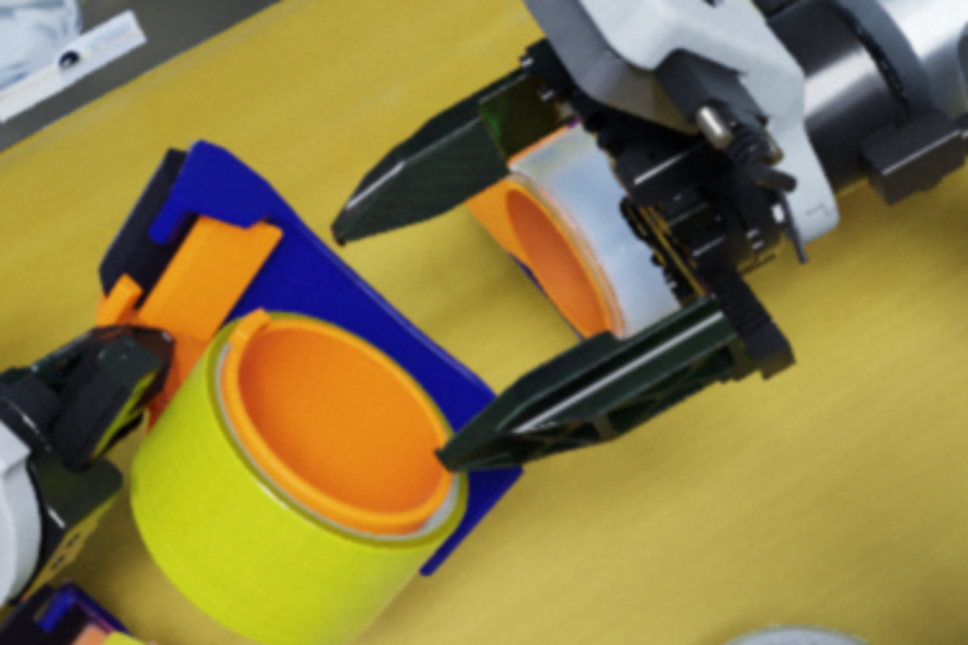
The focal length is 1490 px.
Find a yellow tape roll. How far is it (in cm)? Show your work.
Location: (270, 551)
Opposite edges: (156, 420), (402, 588)
Span in pixels = sqrt((402 - 156)^2 + (588 - 420)^2) = 298 px
True span ≈ 8.2 cm
Depth = focal length * true span / span in pixels = 1490 * 8.2 / 298 = 41.0 cm
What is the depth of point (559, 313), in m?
0.605
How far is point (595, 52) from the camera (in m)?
0.323
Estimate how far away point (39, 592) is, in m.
0.549
